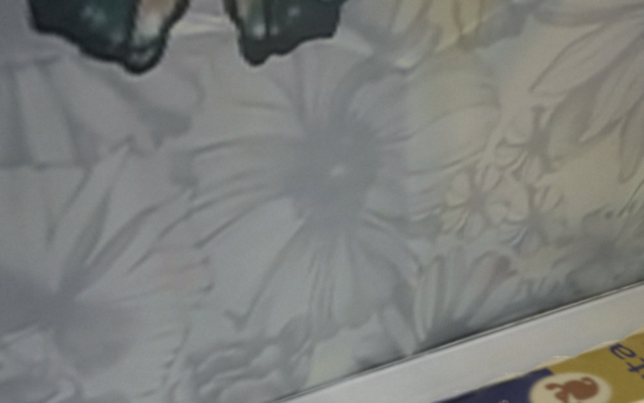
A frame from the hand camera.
Q1. How far away does the spot at pixel x=451, y=395 sit from the point where this was shot?
Options: 0.287m | 0.436m
A1. 0.436m

Q2. Compute the norm of the vector from the spot at pixel x=633, y=395 to the spot at pixel x=535, y=397.
Options: 0.064m | 0.175m | 0.106m
A2. 0.064m

Q3. Estimate the true distance between the spot at pixel x=606, y=347 and the spot at pixel x=451, y=395.
Options: 0.049m | 0.078m | 0.123m | 0.031m
A3. 0.123m

Q4. Tell me how far into the scene the spot at pixel x=606, y=347 sits, measured from the camera.
Options: 0.302m | 0.460m
A4. 0.460m

Q5. Distance between the spot at pixel x=534, y=380 and the spot at pixel x=544, y=389 please
A5. 0.012m

Q6. Say the depth of the spot at pixel x=535, y=397.
Options: 0.425m | 0.239m | 0.134m
A6. 0.425m

Q7. From where this photo was taken, how far away is the spot at pixel x=581, y=390?
Options: 0.427m | 0.208m
A7. 0.427m

